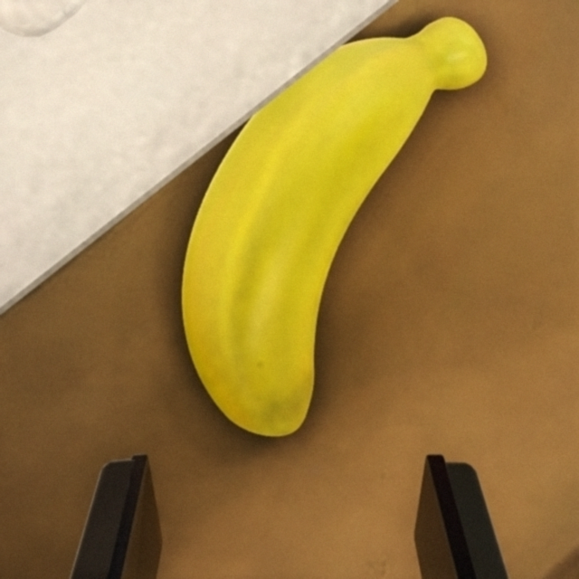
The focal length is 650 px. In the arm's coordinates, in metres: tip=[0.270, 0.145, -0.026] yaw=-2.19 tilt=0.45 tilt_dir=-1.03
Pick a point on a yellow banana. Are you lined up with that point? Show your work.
Yellow banana: pixel (276, 281)
Where the gripper would land: (263, 435)
Offset right in the picture ≈ 0.001 m
Offset up in the picture ≈ 0.035 m
Picture right, in the arm's axes = (cos(yaw), sin(yaw)) = (cos(-2.19), sin(-2.19)) = (-0.580, -0.814)
Picture up, in the arm's axes = (-sin(yaw), cos(yaw)) = (0.814, -0.580)
Move = offset right × picture right + offset up × picture up = 0.001 × (-0.580, -0.814) + 0.035 × (0.814, -0.580) = (0.028, -0.021) m
New position = tip + move = (0.270, 0.145) + (0.028, -0.021) = (0.298, 0.124) m
Distance to move = √(0.028² + (-0.021)²) = 0.035 m
Lined up (within 0.02 m)? 0.035 ≥ 0.02, so no
